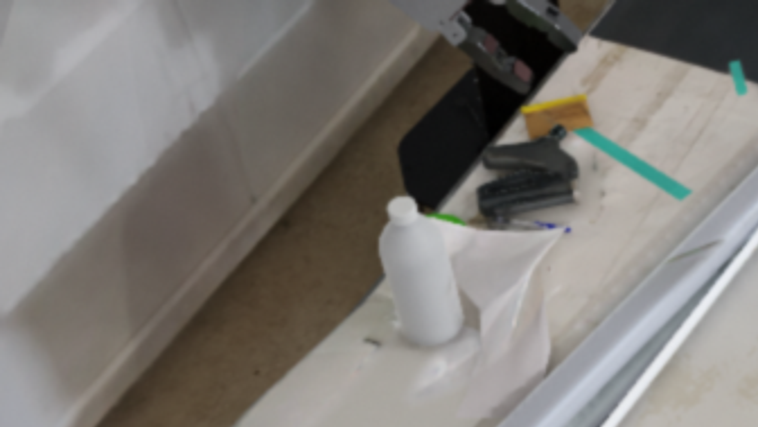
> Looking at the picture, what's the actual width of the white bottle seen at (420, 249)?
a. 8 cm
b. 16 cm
a.
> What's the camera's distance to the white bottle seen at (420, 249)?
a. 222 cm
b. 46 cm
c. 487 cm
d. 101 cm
a.
